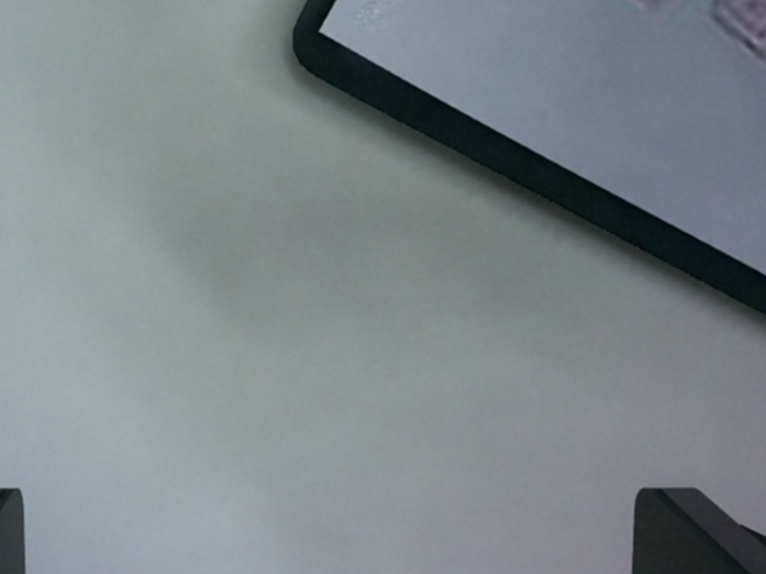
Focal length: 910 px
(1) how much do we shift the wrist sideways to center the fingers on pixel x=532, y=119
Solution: 56 mm right.
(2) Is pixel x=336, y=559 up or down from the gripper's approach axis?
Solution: Down.
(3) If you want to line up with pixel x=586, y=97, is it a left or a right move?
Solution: Right.
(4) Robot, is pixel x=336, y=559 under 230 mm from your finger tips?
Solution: Yes.
